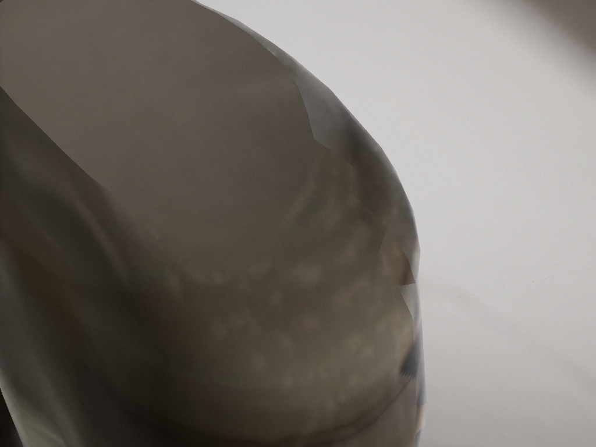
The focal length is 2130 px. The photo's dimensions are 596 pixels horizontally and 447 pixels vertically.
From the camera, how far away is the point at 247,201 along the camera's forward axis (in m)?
0.423

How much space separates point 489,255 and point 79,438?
8.59 inches

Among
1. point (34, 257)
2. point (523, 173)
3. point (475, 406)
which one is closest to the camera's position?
point (34, 257)

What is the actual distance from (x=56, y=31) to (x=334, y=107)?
0.059m

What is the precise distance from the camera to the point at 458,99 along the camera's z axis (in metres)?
0.713

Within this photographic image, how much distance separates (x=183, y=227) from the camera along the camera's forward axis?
1.377ft

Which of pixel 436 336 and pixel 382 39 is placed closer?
pixel 436 336

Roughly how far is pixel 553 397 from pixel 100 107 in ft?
0.856

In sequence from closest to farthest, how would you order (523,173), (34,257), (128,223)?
(128,223) → (34,257) → (523,173)

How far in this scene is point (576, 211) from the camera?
68.8 centimetres

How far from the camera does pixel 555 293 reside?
67.1 cm

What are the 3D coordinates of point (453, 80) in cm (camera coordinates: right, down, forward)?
(5.2, -4.8, 71.7)

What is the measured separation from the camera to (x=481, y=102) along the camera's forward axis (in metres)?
0.712

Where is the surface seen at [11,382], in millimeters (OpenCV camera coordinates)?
(-70, 39, 524)

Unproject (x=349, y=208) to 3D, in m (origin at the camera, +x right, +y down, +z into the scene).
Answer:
(0.010, -0.003, 0.428)

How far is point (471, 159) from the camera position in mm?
700

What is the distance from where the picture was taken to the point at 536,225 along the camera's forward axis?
685 millimetres

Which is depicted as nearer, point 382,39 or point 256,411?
point 256,411

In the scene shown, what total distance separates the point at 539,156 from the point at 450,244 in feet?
0.149

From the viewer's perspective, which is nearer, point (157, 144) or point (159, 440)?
point (157, 144)

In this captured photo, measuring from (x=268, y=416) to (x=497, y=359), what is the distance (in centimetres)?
23.0

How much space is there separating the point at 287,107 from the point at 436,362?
0.240 meters

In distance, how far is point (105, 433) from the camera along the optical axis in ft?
1.565
